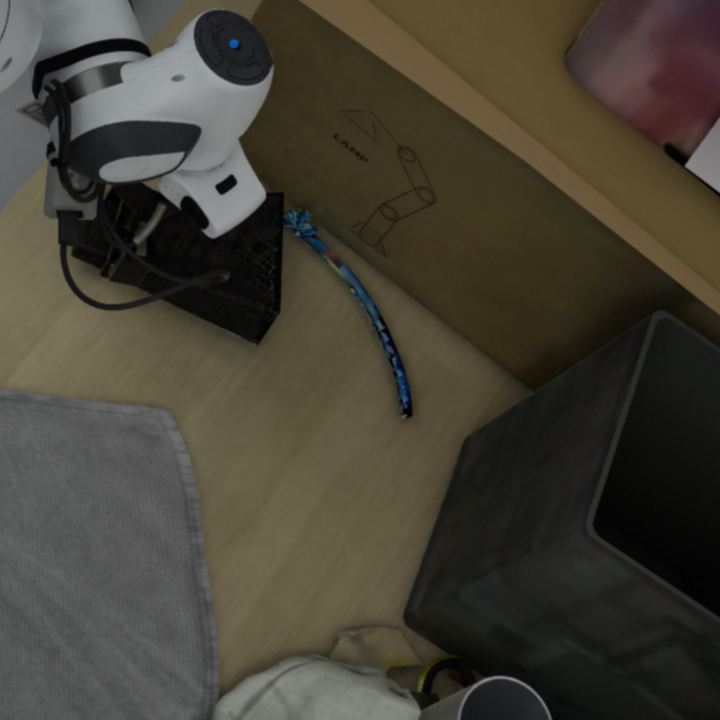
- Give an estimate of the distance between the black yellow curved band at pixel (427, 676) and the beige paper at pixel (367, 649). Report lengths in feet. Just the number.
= 0.2
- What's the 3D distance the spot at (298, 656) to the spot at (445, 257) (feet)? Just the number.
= 1.3
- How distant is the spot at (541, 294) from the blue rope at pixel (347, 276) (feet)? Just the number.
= 0.7
